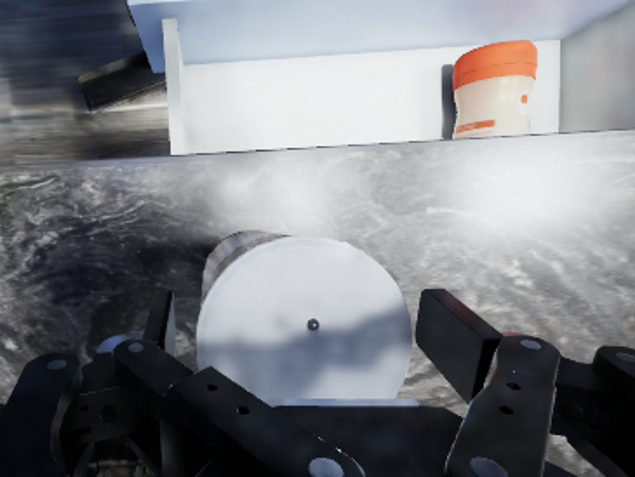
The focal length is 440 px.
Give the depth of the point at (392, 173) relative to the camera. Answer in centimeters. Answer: 35.4 centimeters, roughly.
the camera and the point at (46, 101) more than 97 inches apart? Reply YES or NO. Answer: NO.
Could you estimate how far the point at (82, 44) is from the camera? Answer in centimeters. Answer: It's 106.1 centimeters away.
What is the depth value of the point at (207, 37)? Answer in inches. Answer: Somewhere near 16.8 inches.
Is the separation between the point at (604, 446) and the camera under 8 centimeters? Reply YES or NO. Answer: NO.
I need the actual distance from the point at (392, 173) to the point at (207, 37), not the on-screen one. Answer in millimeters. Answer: Best guess: 231 millimeters.
